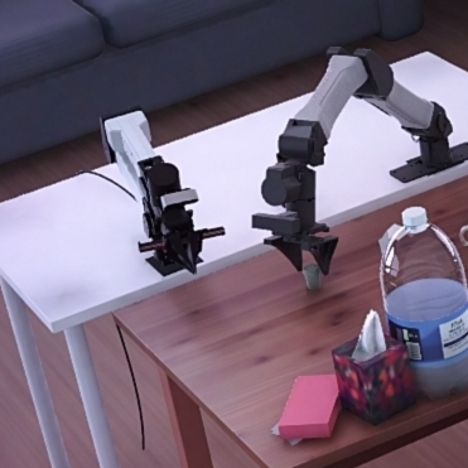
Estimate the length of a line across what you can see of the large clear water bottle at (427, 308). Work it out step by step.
Real span: about 30.7 cm
Opposite edges: (415, 226), (441, 398)
Span in pixels = sqrt((441 - 415)^2 + (398 - 226)^2) = 174 px
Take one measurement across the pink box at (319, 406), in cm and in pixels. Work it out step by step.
Real span: about 9.4 cm
Opposite edges: (285, 406), (340, 406)
Span in pixels = 340 - 285 = 55 px
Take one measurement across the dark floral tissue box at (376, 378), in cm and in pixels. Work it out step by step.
Real span: about 12.8 cm
Opposite edges: (338, 386), (411, 372)
Span in pixels = sqrt((411 - 338)^2 + (386 - 372)^2) = 74 px
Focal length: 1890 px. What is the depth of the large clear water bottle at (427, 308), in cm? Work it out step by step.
Depth = focal length * real span / span in pixels = 1890 * 30.7 / 174 = 333.5 cm
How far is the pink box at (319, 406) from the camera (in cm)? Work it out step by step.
Depth = focal length * real span / span in pixels = 1890 * 9.4 / 55 = 323.0 cm
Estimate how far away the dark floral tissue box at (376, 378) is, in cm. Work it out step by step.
Depth = focal length * real span / span in pixels = 1890 * 12.8 / 74 = 326.9 cm
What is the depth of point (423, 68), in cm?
444.0
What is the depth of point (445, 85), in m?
4.336
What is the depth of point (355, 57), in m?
3.605
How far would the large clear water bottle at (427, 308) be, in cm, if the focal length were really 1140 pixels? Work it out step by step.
Depth = focal length * real span / span in pixels = 1140 * 30.7 / 174 = 201.1 cm
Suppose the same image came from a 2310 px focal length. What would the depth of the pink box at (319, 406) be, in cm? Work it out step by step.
Depth = focal length * real span / span in pixels = 2310 * 9.4 / 55 = 394.8 cm
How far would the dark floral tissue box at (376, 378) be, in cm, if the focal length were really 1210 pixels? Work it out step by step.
Depth = focal length * real span / span in pixels = 1210 * 12.8 / 74 = 209.3 cm
